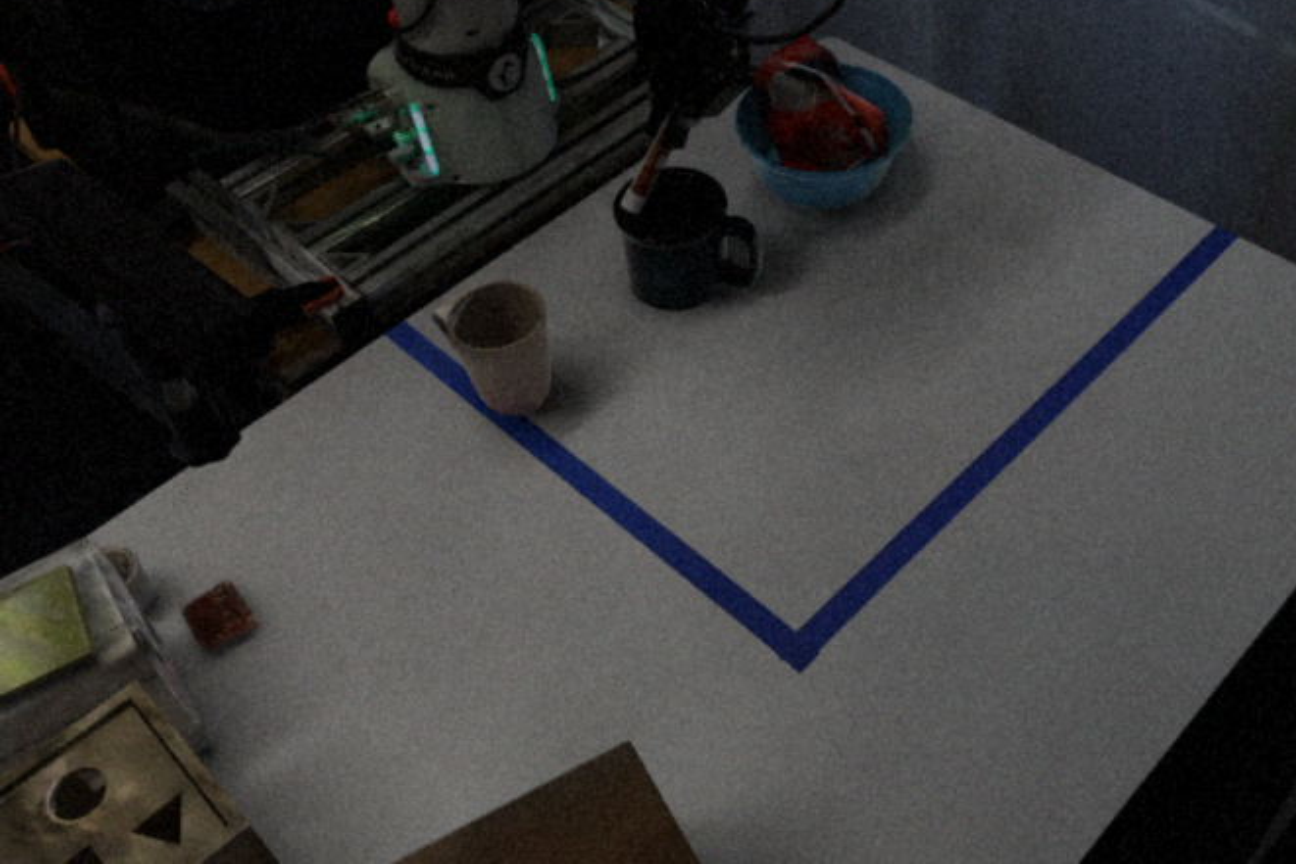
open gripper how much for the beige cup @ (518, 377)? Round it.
8 centimeters
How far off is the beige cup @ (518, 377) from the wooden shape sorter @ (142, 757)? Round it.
42 centimeters
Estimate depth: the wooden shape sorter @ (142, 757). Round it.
84 centimeters
